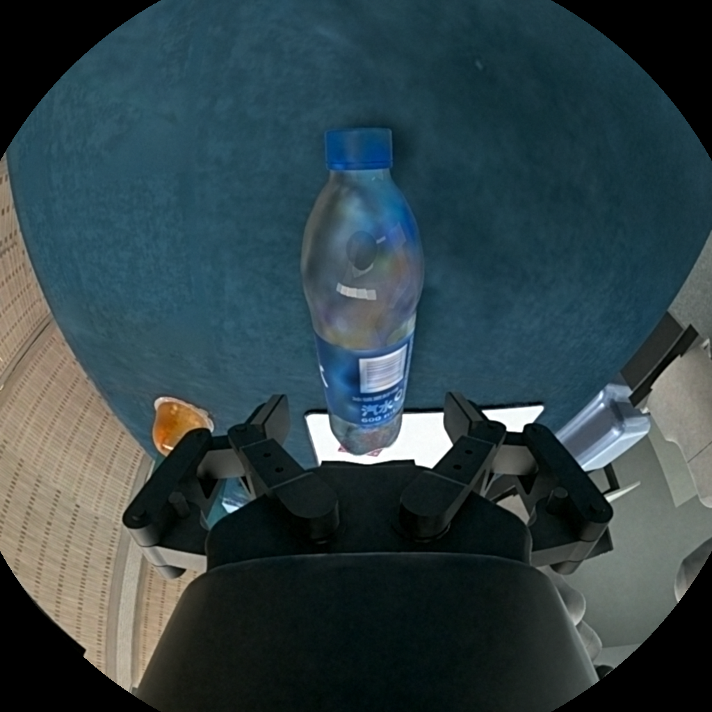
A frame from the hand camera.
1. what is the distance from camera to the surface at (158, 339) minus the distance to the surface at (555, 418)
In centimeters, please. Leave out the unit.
-10.5
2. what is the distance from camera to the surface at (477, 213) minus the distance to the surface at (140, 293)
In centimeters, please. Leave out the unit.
-3.7
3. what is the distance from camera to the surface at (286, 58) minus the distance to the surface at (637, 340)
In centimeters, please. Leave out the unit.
-13.5
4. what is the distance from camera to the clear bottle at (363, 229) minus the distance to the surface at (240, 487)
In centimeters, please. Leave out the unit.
-25.7
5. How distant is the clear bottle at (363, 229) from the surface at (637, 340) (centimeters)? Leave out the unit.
36.2
